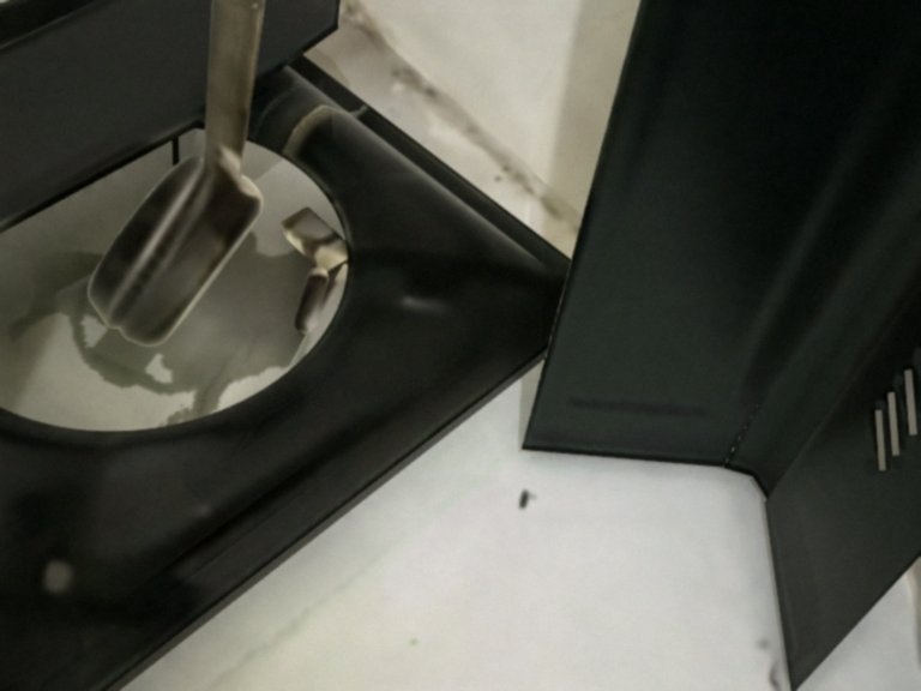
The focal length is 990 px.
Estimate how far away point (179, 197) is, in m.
0.271
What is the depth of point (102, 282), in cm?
27.4
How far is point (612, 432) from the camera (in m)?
0.293
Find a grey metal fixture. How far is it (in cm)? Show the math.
Position in the image: (168, 263)
Edge pixels: (134, 341), (257, 58)
Span in pixels = sqrt((257 - 134)^2 + (341 - 58)^2) = 309 px
Actual span: about 8.7 cm
Distance = focal length * actual span / span in pixels = 990 * 8.7 / 309 = 27.9 cm
